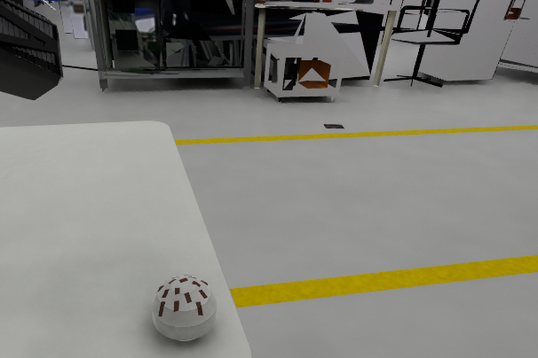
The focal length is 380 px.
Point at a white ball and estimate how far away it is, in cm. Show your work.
Pixel: (172, 315)
Endpoints: (184, 274), (184, 340)
Apparent size = 340 - 274 = 66 px
Real size ≈ 4.7 cm
Distance from the camera = focal length × real size / apparent size = 380 × 4.7 / 66 = 27.1 cm
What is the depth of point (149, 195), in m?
0.468
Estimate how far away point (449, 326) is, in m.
1.188
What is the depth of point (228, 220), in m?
1.687
